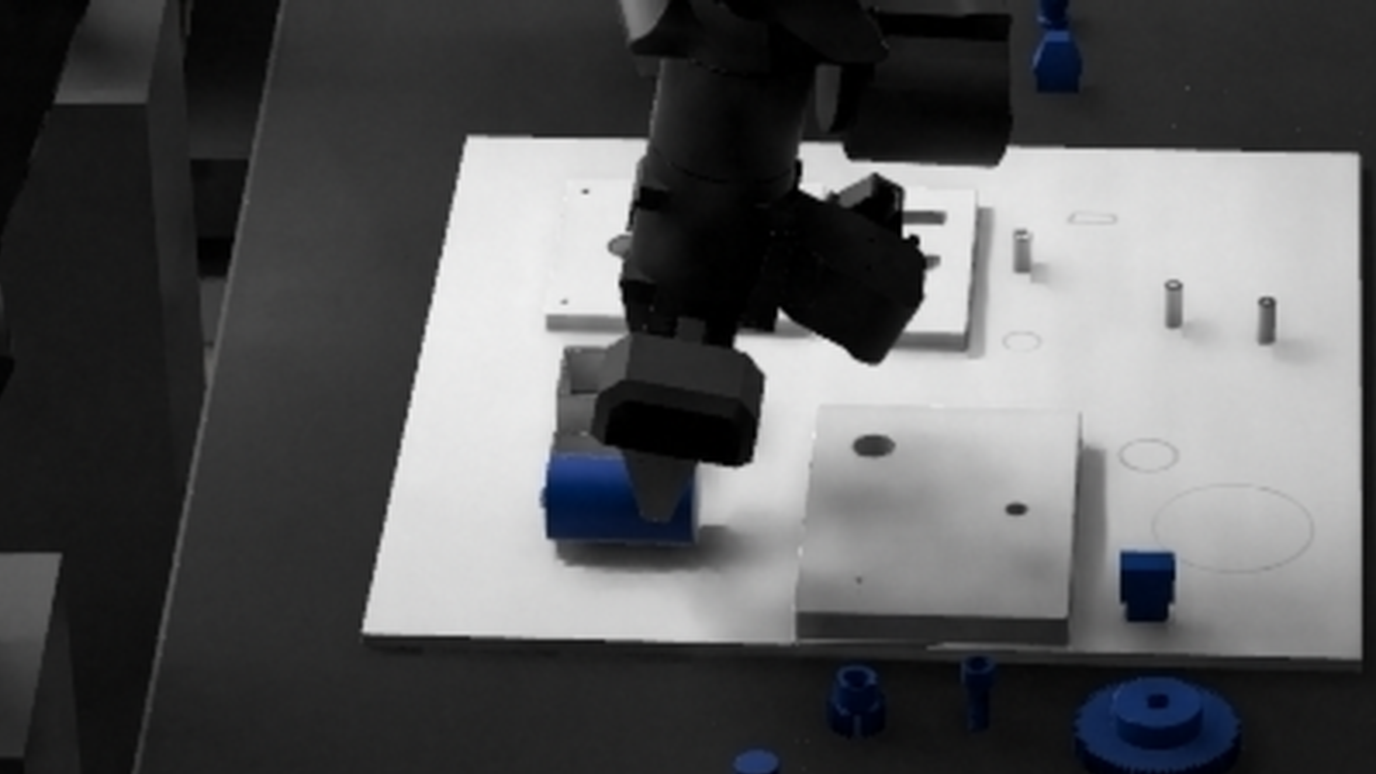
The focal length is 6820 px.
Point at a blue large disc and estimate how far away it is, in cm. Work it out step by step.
Location: (1121, 730)
Opposite edges: (1071, 735), (1241, 735)
Apparent span = 1241 - 1071 = 170 px
Actual span ≈ 6.3 cm
Depth = focal length * actual span / apparent span = 6820 * 6.3 / 170 = 252.7 cm
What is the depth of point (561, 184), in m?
2.909
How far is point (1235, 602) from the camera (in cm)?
263.2
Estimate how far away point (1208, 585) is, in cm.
264.3
